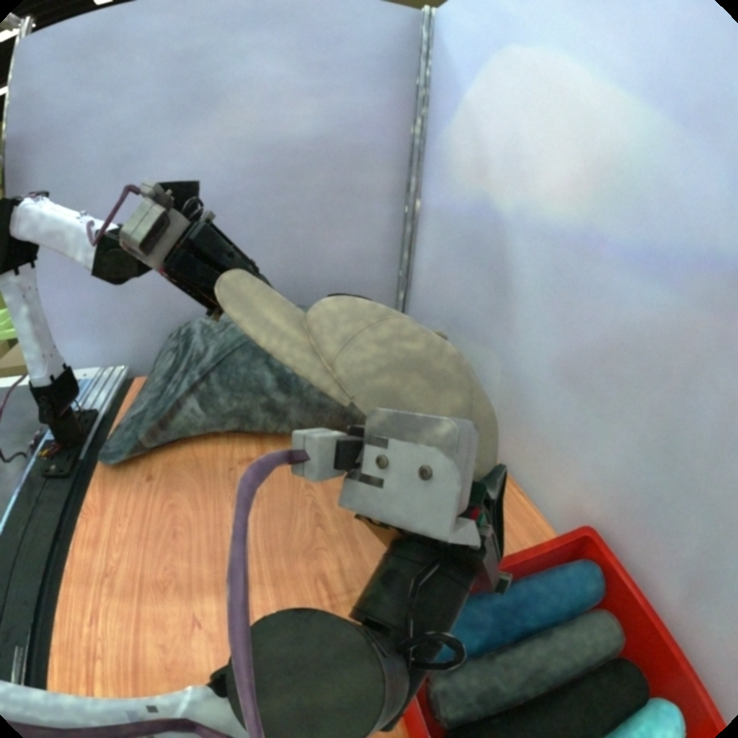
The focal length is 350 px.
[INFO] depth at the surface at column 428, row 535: 11.6cm
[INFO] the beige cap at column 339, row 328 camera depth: 22.6cm
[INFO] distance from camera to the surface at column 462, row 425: 12.5cm
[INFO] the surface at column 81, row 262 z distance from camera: 32.4cm
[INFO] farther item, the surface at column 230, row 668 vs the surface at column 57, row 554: the surface at column 57, row 554
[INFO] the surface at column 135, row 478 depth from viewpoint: 45.9cm
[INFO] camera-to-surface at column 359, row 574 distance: 37.9cm
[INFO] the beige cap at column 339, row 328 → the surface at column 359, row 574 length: 32.0cm
